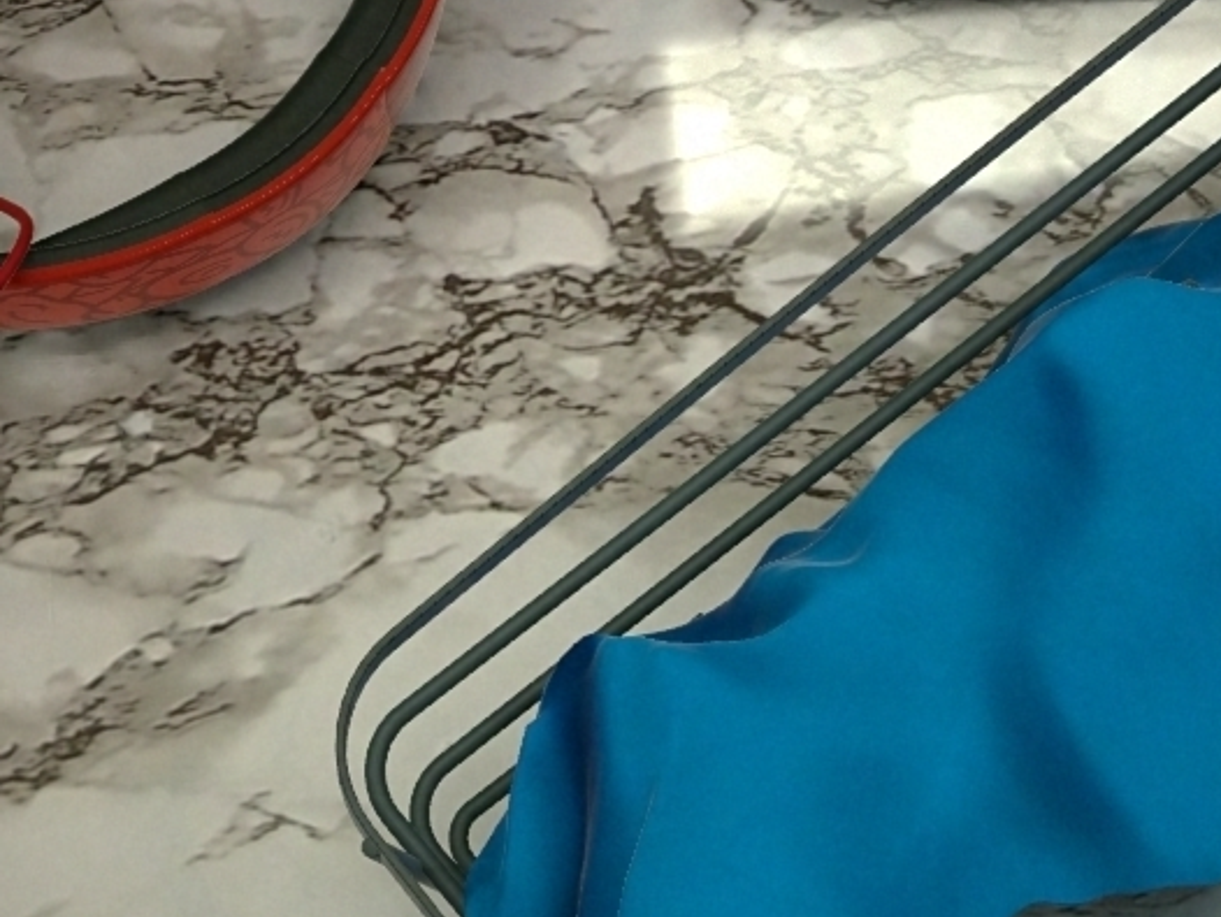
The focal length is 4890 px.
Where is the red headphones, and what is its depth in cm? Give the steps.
Location: (261, 170)
Edges: (66, 327), (445, 0)
Size in the image = √((445 − 66)² + (327 − 0)²) = 501 px
True size ≈ 9.7 cm
Distance = focal length × true size / size in the image = 4890 × 9.7 / 501 = 94.7 cm
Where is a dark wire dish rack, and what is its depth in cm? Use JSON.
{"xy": [439, 876], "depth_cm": 82.9}
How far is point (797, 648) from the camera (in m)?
0.805
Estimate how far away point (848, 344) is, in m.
0.961
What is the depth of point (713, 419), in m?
0.958
